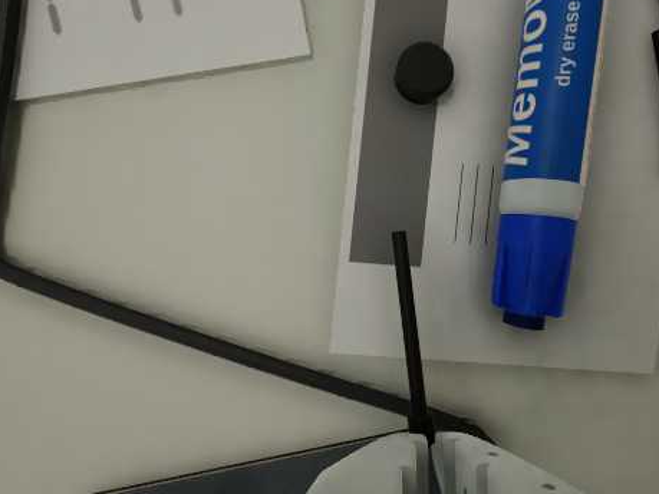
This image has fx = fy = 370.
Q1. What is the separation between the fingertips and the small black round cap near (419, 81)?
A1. 8.8 centimeters.

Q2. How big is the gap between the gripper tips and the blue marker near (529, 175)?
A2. 7.1 centimeters.

